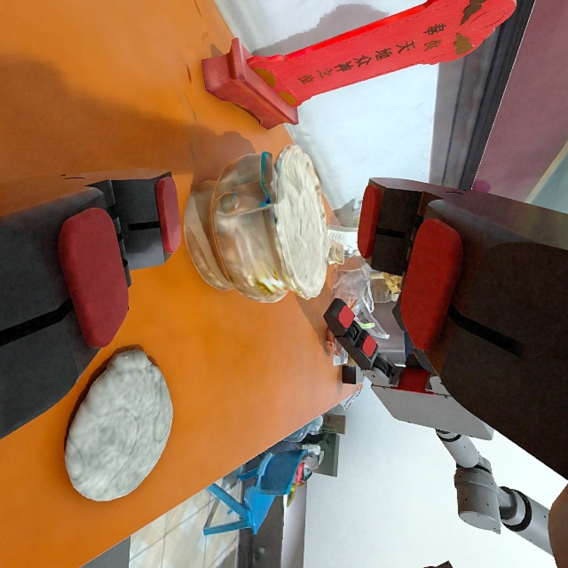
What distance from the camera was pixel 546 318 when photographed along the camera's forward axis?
53 mm

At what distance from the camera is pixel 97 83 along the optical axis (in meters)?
0.221

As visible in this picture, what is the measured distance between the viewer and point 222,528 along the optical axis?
1.428 meters

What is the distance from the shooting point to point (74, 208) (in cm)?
6.9

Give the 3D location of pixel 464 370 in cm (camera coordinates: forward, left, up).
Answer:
(6.7, -4.2, -2.0)

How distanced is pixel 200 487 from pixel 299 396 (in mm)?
293

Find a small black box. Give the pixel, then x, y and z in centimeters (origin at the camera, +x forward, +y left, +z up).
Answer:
(351, 373), at (89.4, -20.5, -27.3)

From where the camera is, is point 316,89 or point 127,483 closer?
point 127,483

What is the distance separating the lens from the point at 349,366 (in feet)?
2.959

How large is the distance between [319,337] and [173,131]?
54.6 cm

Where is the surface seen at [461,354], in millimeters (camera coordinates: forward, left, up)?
(67, -41, -16)

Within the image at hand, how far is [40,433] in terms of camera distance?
176mm

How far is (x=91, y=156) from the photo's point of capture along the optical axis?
215mm

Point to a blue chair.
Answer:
(270, 469)

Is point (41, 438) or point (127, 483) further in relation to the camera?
point (127, 483)

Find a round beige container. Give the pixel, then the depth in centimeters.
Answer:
(274, 218), 24.5 centimeters

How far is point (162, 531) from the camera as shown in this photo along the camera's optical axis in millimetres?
1237

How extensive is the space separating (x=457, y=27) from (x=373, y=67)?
0.309ft

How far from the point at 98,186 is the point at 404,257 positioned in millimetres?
121

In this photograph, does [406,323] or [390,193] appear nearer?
[406,323]
